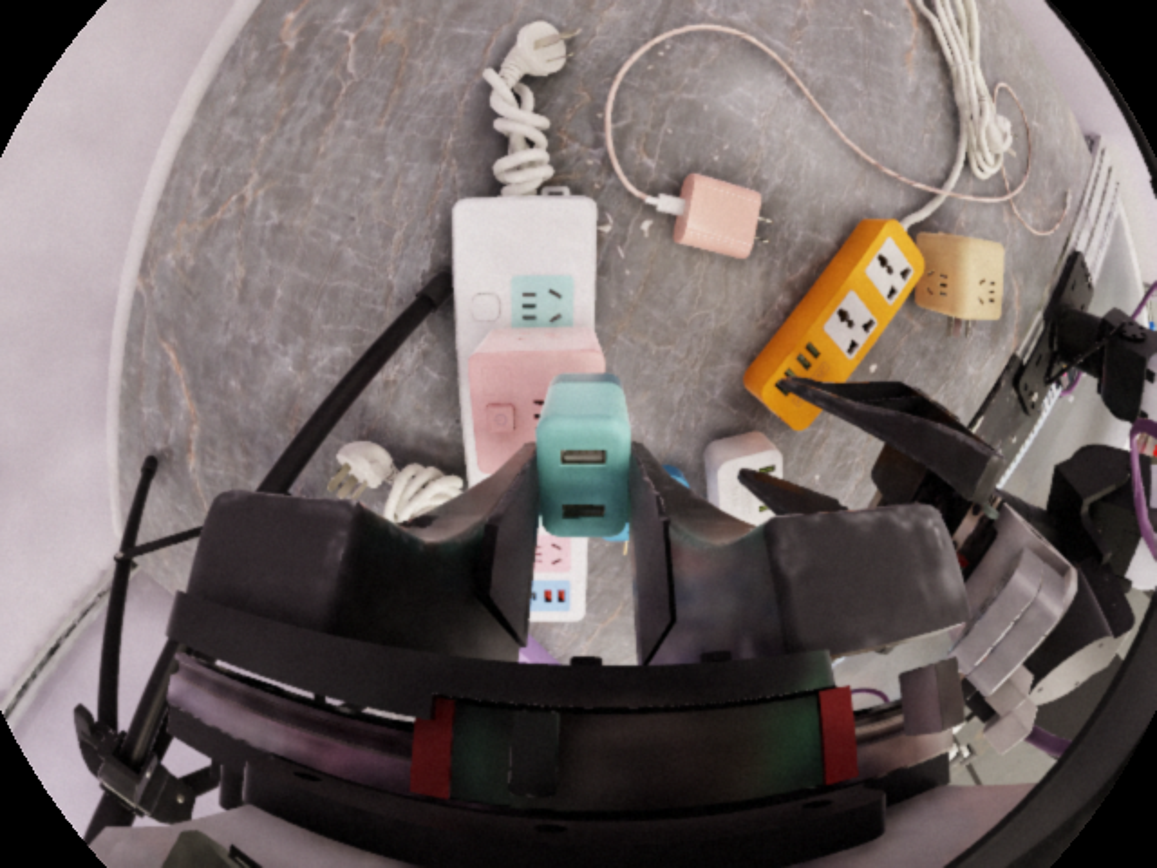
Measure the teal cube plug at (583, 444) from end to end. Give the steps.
Real size ≈ 5.6 cm
Edges: (583, 372), (583, 537)
Apparent size = 537 − 372 = 165 px
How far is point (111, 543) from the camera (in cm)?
33.8
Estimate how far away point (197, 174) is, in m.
0.201
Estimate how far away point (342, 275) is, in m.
0.246
